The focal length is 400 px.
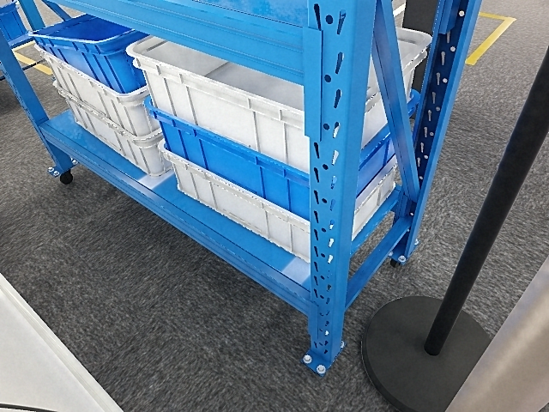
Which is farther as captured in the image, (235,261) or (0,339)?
(235,261)

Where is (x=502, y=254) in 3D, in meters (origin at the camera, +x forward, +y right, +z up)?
(1.181, 0.665, -0.142)

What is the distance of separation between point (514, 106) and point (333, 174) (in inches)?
60.97

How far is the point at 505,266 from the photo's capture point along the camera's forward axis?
1.151 metres

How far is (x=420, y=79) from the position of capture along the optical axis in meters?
1.563

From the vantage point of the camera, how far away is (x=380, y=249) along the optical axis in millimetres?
965

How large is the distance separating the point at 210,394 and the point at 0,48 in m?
1.129

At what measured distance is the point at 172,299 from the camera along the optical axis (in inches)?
45.20

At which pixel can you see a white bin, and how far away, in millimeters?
(216, 188), 939 millimeters

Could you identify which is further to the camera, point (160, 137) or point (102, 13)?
point (160, 137)

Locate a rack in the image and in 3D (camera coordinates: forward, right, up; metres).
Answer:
[316, 44], at (0.423, 0.044, 0.169)

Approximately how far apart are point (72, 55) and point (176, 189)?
1.410 ft

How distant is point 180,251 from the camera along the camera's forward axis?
1.271 meters

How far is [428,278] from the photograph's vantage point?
1.140 meters

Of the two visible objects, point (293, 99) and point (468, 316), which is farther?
point (468, 316)

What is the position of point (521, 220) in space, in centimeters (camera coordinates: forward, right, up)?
(126.7, 77.3, -4.4)

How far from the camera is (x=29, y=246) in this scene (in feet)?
4.366

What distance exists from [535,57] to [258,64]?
2.056 meters

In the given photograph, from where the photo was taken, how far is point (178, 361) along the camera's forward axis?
1.018 metres

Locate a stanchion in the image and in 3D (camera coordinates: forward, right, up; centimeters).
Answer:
(419, 366), at (92.8, 33.2, -36.9)
